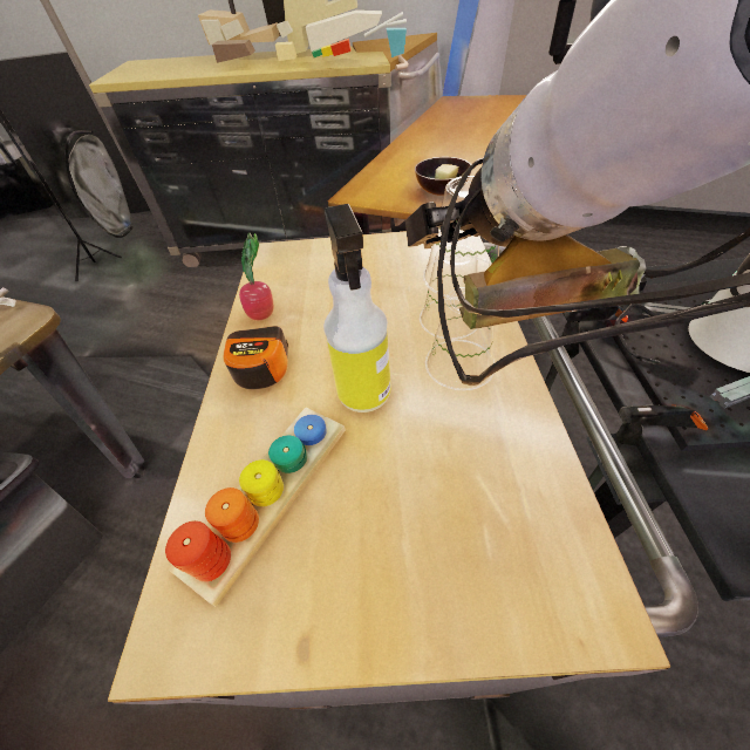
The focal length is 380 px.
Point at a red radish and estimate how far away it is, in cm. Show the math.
Location: (259, 297)
Opposite edges: (243, 247), (261, 319)
Size in the image = sqrt((261 - 243)^2 + (319 - 247)^2) = 74 px
True size ≈ 11.0 cm
Distance = focal length * true size / size in the image = 380 * 11.0 / 74 = 56.5 cm
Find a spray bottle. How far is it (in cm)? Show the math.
Location: (354, 334)
Opposite edges: (327, 342), (387, 338)
Size in the image = sqrt((387 - 327)^2 + (342 - 338)^2) = 60 px
True size ≈ 6.5 cm
Distance = focal length * true size / size in the image = 380 * 6.5 / 60 = 41.2 cm
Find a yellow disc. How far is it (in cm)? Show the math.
Location: (245, 483)
Opposite edges: (245, 492), (272, 464)
Size in the image = sqrt((272 - 245)^2 + (492 - 464)^2) = 39 px
True size ≈ 3.7 cm
Distance = focal length * true size / size in the image = 380 * 3.7 / 39 = 36.1 cm
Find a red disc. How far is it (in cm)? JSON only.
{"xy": [197, 553], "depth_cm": 32.1}
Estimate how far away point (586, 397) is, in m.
0.506
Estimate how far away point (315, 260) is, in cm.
72.3
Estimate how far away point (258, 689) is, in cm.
31.0
